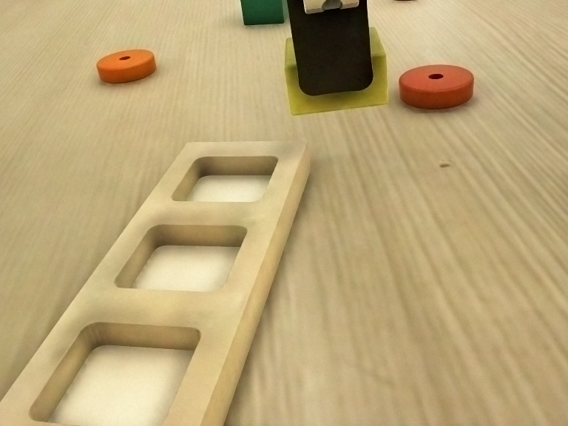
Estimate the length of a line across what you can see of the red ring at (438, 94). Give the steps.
True size ≈ 3.6 cm
Edge pixels: (398, 86), (473, 86)
Apparent size = 473 - 398 = 75 px
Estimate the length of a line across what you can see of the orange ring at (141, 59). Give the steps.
True size ≈ 3.7 cm
Edge pixels: (98, 73), (155, 59)
Apparent size = √((155 - 98)² + (73 - 59)²) = 59 px
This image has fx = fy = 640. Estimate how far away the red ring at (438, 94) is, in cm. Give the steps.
Depth = focal length × true size / apparent size = 640 × 3.6 / 75 = 30.7 cm
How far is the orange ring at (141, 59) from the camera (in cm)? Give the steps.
Depth = focal length × true size / apparent size = 640 × 3.7 / 59 = 40.1 cm
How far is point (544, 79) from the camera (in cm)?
32.9
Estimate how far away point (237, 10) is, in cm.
52.1
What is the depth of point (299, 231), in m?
0.24
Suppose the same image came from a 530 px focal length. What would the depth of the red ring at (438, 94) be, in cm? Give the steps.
Depth = focal length × true size / apparent size = 530 × 3.6 / 75 = 25.4 cm
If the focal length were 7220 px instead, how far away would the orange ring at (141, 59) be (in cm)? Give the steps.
Depth = focal length × true size / apparent size = 7220 × 3.7 / 59 = 452.8 cm
